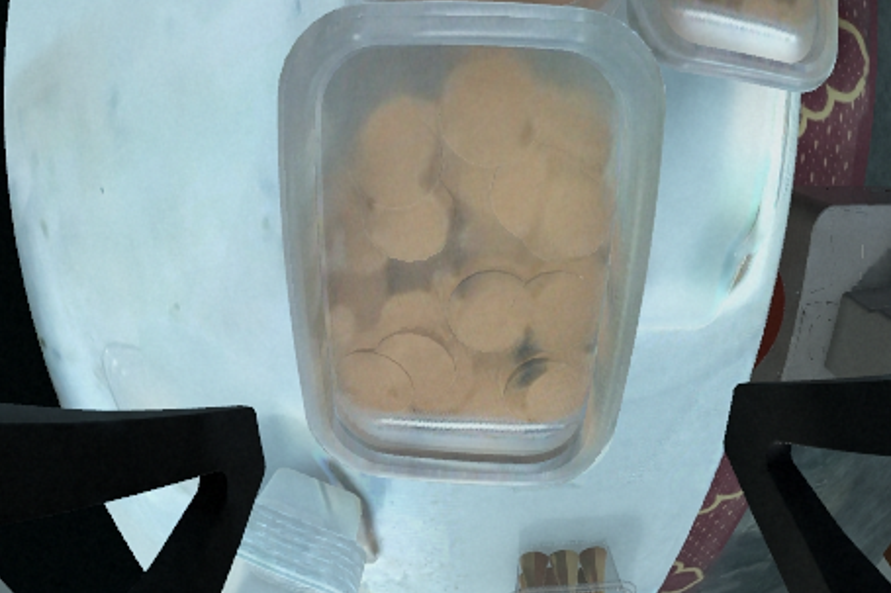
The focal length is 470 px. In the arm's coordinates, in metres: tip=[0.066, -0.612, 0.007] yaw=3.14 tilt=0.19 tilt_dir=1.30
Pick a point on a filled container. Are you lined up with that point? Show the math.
Filled container: pixel (496, 161)
Going straight down, the gripper lands at: (500, 362)
Gap right in the picture ~ -0.002 m
Gap up in the picture ~ 0.045 m
Picture right, in the arm's axes = (cos(yaw), sin(yaw)) = (cos(3.14), sin(3.14)) = (-1.000, 0.002)
Picture up, in the arm's axes = (-sin(yaw), cos(yaw)) = (-0.002, -1.000)
Move = gap right * picture right + gap up * picture up = -0.002 * (-1.000, 0.002) + 0.045 * (-0.002, -1.000) = (0.002, -0.045) m
Target = tip + move = (0.066, -0.612) + (0.002, -0.045) = (0.068, -0.657) m
Length of the move = sqrt(0.002**2 + (-0.045)**2) = 0.045 m
Lined up (within 0.02 m)? 0.045 >= 0.02, so no
